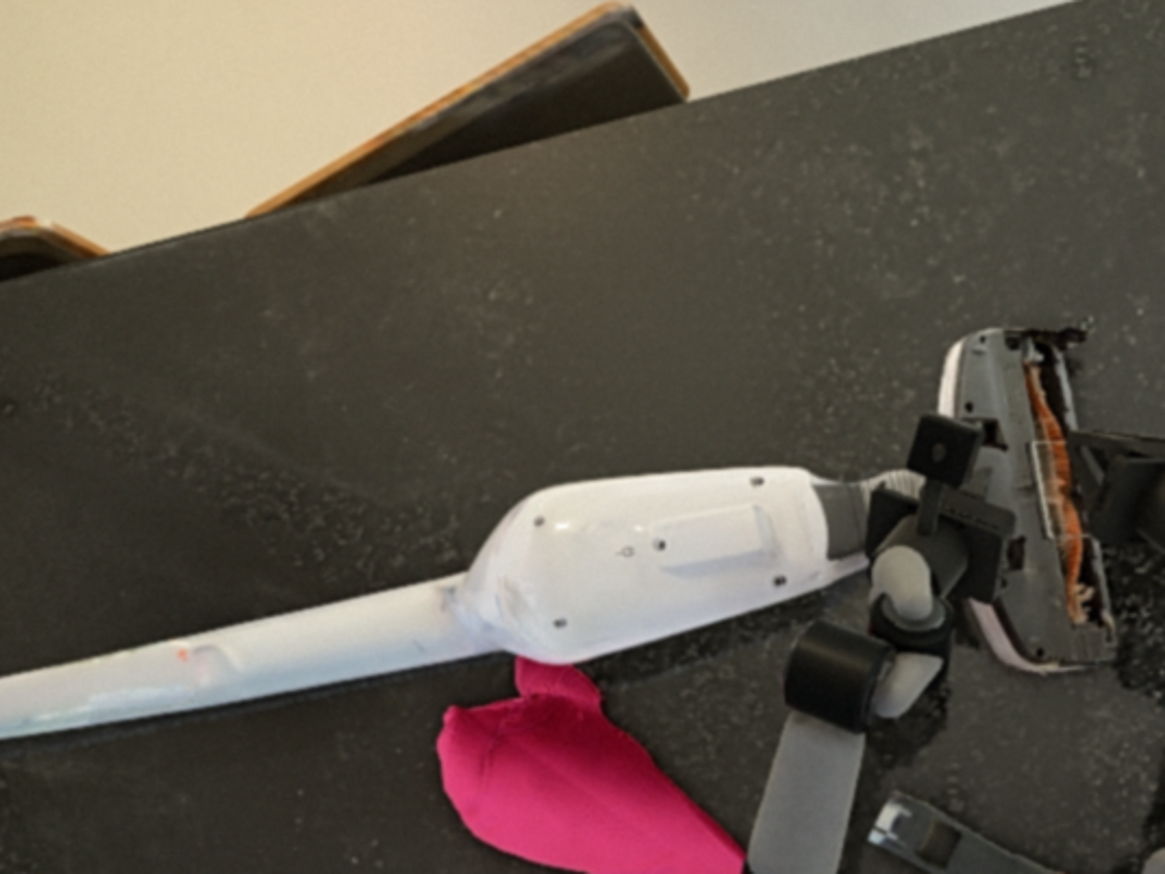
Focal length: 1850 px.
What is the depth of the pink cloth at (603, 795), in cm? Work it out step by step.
Physical size ≈ 12.5 cm
Opposite edges: (531, 860), (649, 754)
Size in pixels = sqrt((649 - 531)^2 + (860 - 754)^2) = 159 px
Distance from the camera = focal length * physical size / size in pixels = 1850 * 12.5 / 159 = 145.4 cm
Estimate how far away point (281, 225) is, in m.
1.612
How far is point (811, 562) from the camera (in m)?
1.395
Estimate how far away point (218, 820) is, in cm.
151.4
